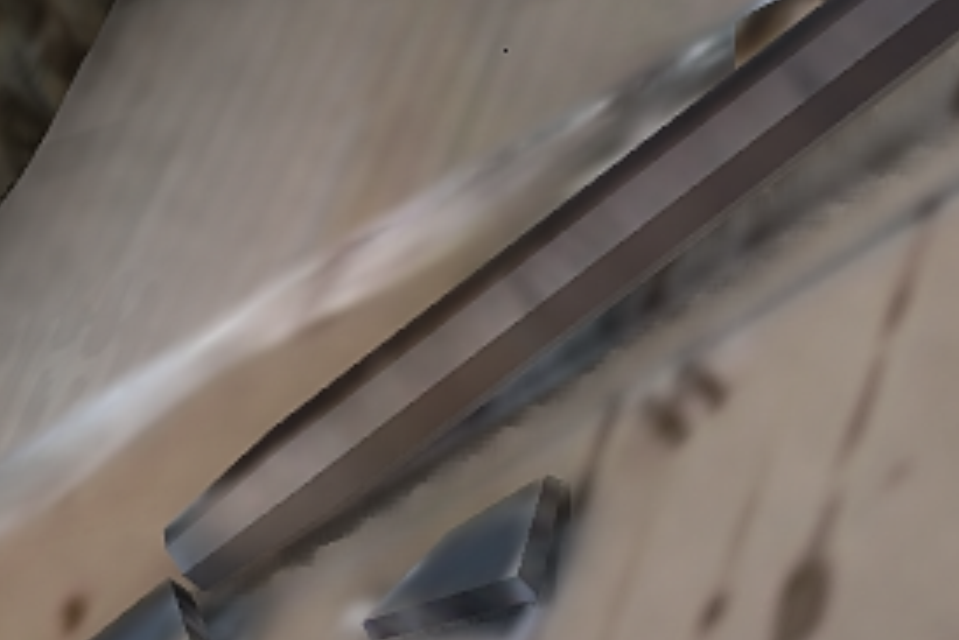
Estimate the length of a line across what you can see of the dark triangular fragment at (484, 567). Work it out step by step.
Physical size: about 3.1 cm
Edge pixels: (368, 636), (552, 528)
Size in the image = sqrt((552 - 368)^2 + (636 - 528)^2) = 213 px
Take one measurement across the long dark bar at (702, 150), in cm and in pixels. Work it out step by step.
Physical size: about 1.6 cm
Edge pixels: (676, 115), (745, 205)
Size in the image = sqrt((745 - 676)^2 + (205 - 115)^2) = 113 px
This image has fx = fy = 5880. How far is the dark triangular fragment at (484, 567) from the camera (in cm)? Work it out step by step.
Distance = focal length * physical size / size in the image = 5880 * 3.1 / 213 = 85.6 cm
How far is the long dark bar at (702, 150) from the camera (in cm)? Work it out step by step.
Distance = focal length * physical size / size in the image = 5880 * 1.6 / 113 = 83.3 cm
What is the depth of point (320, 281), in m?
0.911
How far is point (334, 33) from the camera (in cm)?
96.3
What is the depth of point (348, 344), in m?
0.892
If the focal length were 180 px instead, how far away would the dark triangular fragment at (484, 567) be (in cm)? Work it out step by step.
Distance = focal length * physical size / size in the image = 180 * 3.1 / 213 = 2.6 cm
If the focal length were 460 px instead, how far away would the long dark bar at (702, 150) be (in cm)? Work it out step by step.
Distance = focal length * physical size / size in the image = 460 * 1.6 / 113 = 6.5 cm
